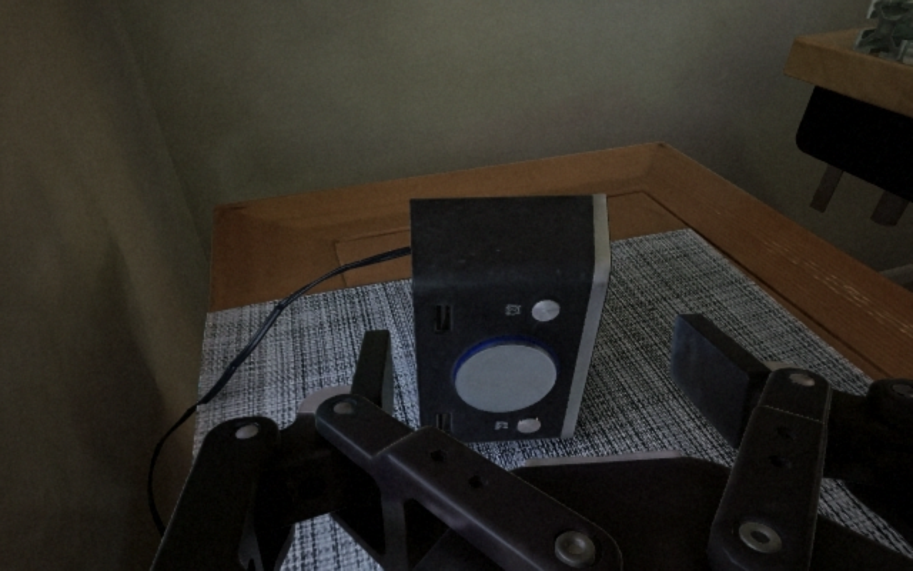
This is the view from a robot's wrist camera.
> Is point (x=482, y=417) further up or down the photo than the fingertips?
down
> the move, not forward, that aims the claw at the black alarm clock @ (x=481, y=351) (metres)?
left: 0.012 meters / down: 0.016 meters
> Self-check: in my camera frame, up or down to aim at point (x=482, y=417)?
down
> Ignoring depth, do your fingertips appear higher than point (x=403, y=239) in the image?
no
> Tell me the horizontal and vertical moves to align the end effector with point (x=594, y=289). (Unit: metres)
right: 0.026 meters / up: 0.009 meters
